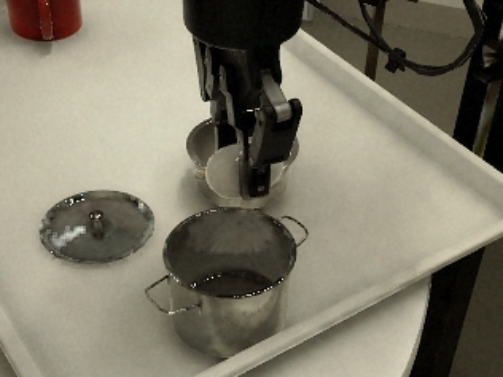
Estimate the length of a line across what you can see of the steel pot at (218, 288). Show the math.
True size ≈ 11.3 cm
Opposite edges: (204, 353), (240, 206)
Apparent size = sqrt((240 - 204)^2 + (353 - 206)^2) = 151 px
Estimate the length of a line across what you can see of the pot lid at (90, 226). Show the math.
True size ≈ 9.4 cm
Opposite edges: (39, 226), (154, 226)
Apparent size = 154 - 39 = 115 px
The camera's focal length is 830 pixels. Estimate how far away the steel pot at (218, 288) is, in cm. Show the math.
Distance from the camera = focal length * true size / apparent size = 830 * 11.3 / 151 = 62.1 cm
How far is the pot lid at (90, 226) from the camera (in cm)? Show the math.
Distance from the camera = focal length * true size / apparent size = 830 * 9.4 / 115 = 67.8 cm
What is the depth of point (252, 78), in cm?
51.2
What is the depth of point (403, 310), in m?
0.669
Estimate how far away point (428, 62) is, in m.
2.476
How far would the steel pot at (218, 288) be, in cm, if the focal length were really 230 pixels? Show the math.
Distance from the camera = focal length * true size / apparent size = 230 * 11.3 / 151 = 17.2 cm
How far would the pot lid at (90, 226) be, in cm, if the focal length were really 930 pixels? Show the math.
Distance from the camera = focal length * true size / apparent size = 930 * 9.4 / 115 = 76.0 cm
